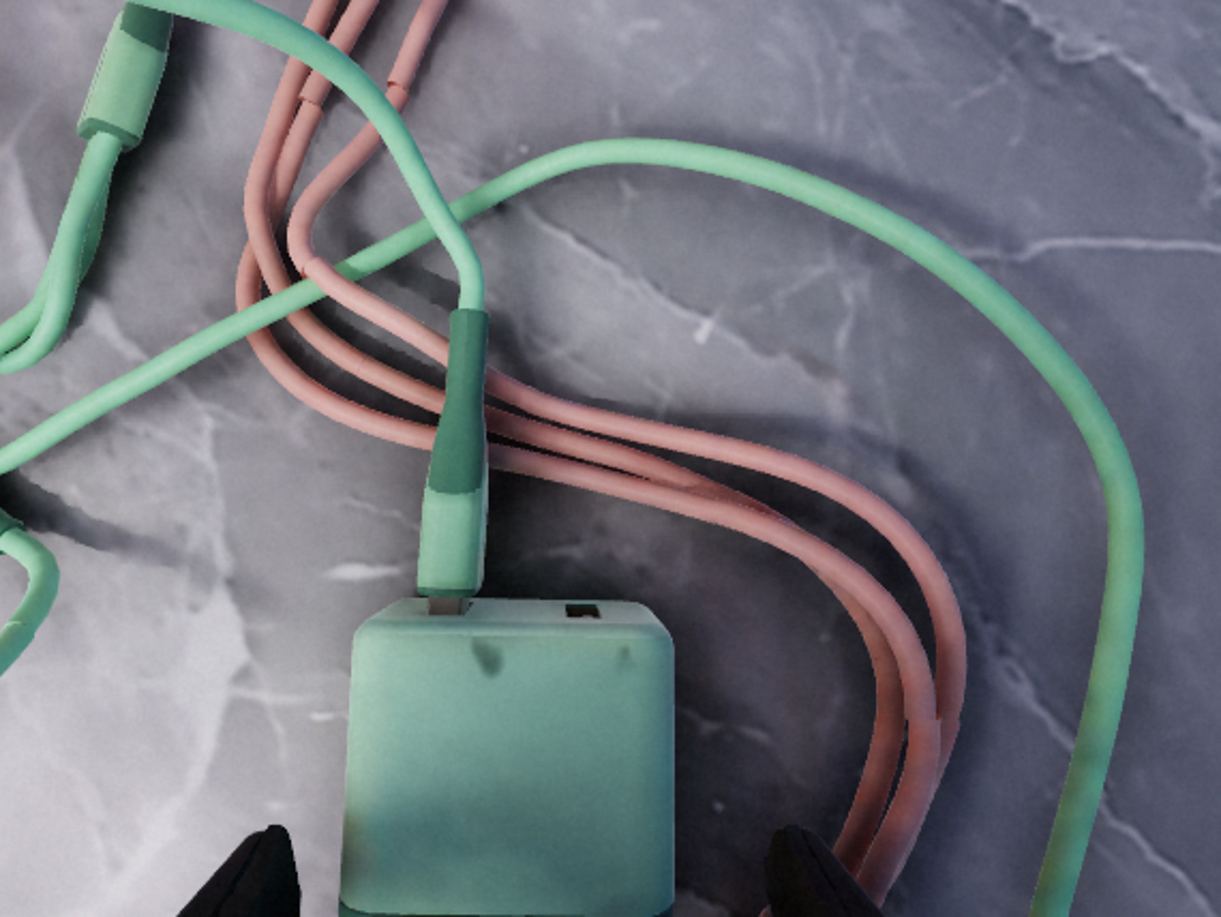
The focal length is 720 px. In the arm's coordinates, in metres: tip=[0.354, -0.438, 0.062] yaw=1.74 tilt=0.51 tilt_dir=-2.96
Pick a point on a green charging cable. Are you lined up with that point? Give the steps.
Green charging cable: pixel (1093, 418)
Where the gripper would land: (539, 809)
Offset right in the picture ≈ 0.069 m
Offset up in the picture ≈ 0.056 m
Picture right, in the arm's axes = (cos(yaw), sin(yaw)) = (cos(1.74), sin(1.74)) = (-0.168, 0.986)
Picture up, in the arm's axes = (-sin(yaw), cos(yaw)) = (-0.986, -0.168)
Move = offset right * picture right + offset up * picture up = 0.069 * (-0.168, 0.986) + 0.056 * (-0.986, -0.168) = (-0.067, 0.059) m
Goal = tip + move = (0.354, -0.438) + (-0.067, 0.059) = (0.287, -0.379) m
Distance to move = sqrt((-0.067)^2 + 0.059^2) = 0.089 m
Lined up (within 0.02 m)? 0.089 >= 0.02, so no
